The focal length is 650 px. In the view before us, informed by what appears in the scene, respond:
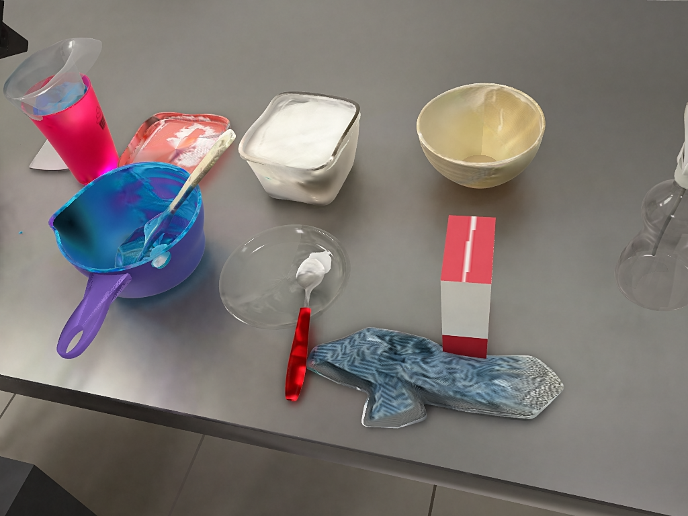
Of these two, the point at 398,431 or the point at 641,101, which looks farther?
the point at 641,101

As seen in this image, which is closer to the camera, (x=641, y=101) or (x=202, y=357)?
(x=202, y=357)

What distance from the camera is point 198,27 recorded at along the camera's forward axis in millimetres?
1112

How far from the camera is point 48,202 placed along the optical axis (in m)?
0.865

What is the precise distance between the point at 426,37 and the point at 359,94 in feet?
0.544

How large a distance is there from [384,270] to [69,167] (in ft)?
1.479

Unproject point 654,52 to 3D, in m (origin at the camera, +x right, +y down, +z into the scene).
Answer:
(0.431, -0.286, 0.903)

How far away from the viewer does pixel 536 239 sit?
71.6 cm

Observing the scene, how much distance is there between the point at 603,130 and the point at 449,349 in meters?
0.385

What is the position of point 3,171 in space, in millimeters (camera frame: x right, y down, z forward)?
(-484, -123, 922)

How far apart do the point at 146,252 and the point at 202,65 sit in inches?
16.74

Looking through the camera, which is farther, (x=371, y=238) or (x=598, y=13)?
(x=598, y=13)

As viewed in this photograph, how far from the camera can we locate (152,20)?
1.149 metres

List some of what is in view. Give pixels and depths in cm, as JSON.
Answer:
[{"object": "piping bag", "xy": [43, 70], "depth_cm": 76.0}, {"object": "blue patterned cloth", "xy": [523, 388], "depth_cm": 59.0}, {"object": "beige bowl", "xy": [474, 141], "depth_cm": 81.2}]

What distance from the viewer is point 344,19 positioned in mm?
1067

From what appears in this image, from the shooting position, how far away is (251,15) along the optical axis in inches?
43.84

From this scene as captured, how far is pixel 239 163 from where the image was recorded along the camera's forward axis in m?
0.866

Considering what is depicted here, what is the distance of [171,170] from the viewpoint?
75.3 cm
